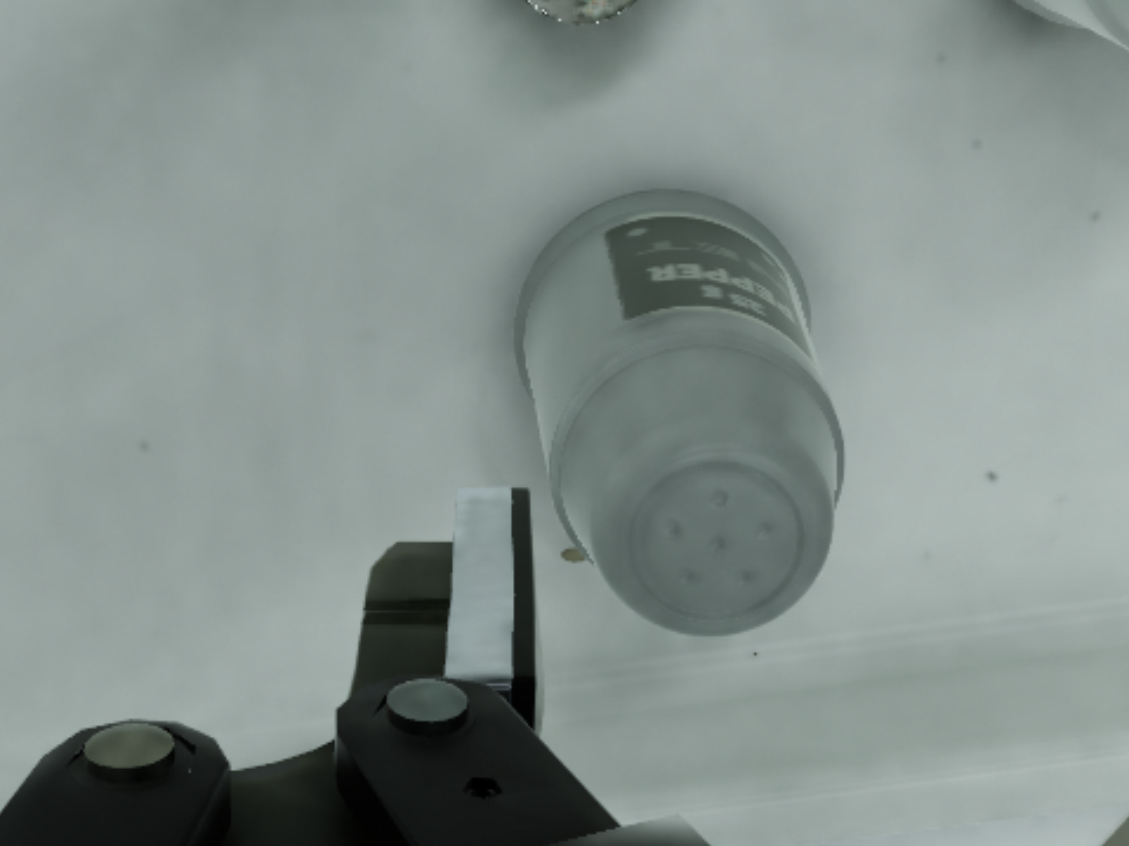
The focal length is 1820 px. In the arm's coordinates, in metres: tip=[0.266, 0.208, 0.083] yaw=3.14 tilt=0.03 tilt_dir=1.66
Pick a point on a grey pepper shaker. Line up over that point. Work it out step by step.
Grey pepper shaker: pixel (717, 408)
Going straight down, the gripper lands at: (756, 360)
Offset right in the picture ≈ -0.006 m
Offset up in the picture ≈ -0.001 m
Picture right, in the arm's axes = (cos(yaw), sin(yaw)) = (cos(3.14), sin(3.14)) = (-1.000, 0.002)
Picture up, in the arm's axes = (-sin(yaw), cos(yaw)) = (-0.002, -1.000)
Move = offset right × picture right + offset up × picture up = -0.006 × (-1.000, 0.002) + (-0.001) × (-0.002, -1.000) = (0.006, 0.001) m
New position = tip + move = (0.266, 0.208) + (0.006, 0.001) = (0.272, 0.209) m
Distance to move = √(0.006² + 0.001²) = 0.006 m
Lined up before moving (within 0.02 m)? 0.006 < 0.02, so yes
